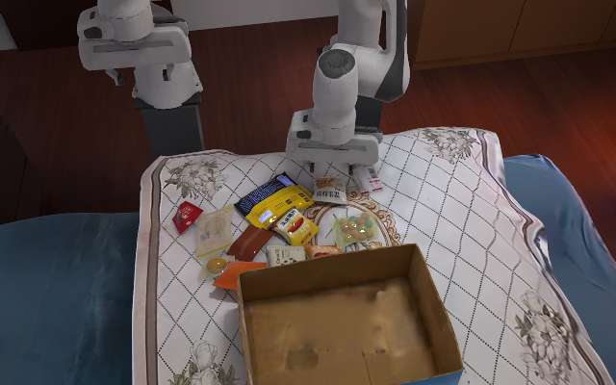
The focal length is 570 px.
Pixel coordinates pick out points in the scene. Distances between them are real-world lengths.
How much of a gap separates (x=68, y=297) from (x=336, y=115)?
0.871 meters

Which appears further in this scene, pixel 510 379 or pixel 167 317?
pixel 167 317

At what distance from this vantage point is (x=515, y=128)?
2672mm

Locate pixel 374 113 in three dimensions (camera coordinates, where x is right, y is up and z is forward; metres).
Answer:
(0.192, 0.228, 1.637)

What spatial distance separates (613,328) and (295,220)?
0.866m

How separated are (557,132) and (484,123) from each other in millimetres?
334

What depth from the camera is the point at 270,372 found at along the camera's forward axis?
3.314 feet

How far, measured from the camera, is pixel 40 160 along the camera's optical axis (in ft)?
8.388

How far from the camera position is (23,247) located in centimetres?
156.3

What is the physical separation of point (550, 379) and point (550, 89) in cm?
215.3

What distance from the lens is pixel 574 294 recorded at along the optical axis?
148.1cm

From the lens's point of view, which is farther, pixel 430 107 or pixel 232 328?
pixel 430 107

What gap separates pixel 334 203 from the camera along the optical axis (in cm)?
129.6

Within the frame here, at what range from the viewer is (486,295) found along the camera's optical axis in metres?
1.107

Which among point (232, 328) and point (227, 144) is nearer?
point (232, 328)

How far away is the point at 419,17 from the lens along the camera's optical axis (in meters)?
2.710

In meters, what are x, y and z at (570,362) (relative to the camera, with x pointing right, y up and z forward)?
(0.487, -0.316, 1.059)
